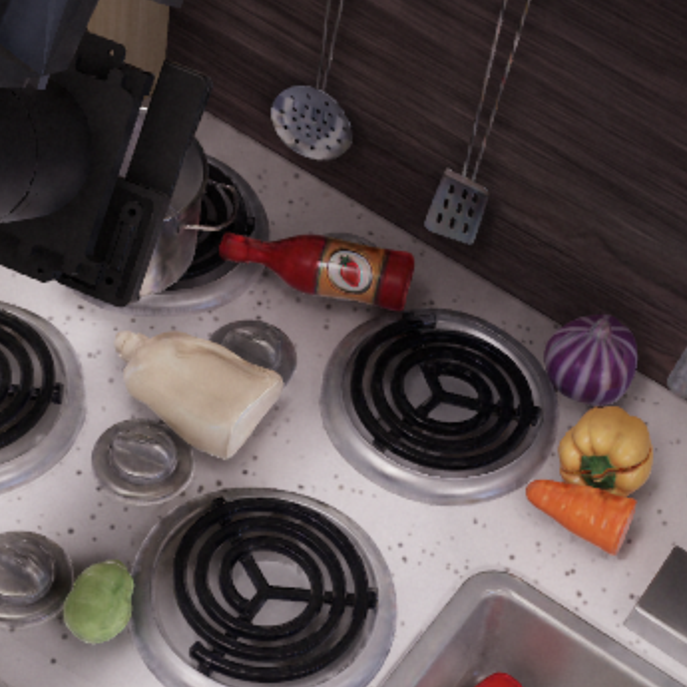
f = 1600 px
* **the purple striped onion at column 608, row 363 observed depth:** 35.1 inches.
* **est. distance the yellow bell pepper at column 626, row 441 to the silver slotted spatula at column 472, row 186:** 6.9 inches.
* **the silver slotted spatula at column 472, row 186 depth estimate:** 36.1 inches.
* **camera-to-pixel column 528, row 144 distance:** 35.2 inches.
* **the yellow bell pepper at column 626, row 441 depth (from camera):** 33.4 inches.
